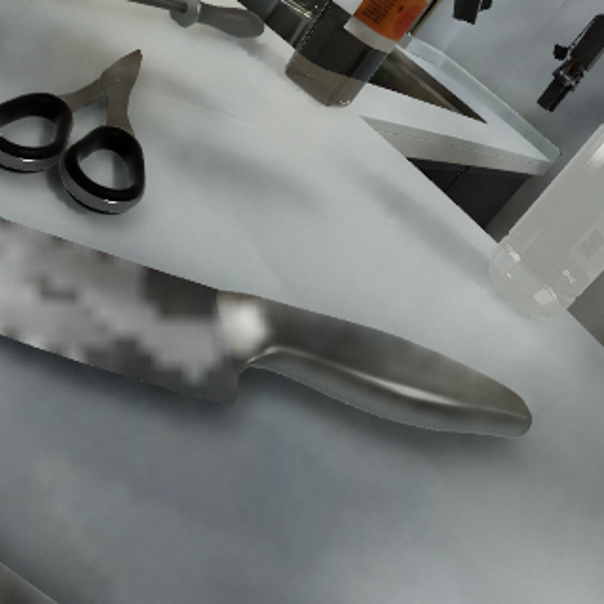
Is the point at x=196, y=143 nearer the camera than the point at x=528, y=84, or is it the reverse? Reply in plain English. Weighing the point at x=196, y=143 against the point at x=528, y=84 for camera distance, the nearer is the point at x=196, y=143.
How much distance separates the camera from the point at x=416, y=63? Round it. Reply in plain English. The z-distance from the camera to the point at x=416, y=63 is 114 centimeters.
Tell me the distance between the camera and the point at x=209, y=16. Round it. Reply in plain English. The camera sees the point at x=209, y=16 at a depth of 44 centimeters.
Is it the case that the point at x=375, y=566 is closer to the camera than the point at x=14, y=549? No
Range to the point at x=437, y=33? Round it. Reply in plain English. The point at x=437, y=33 sits 129 centimeters from the camera.
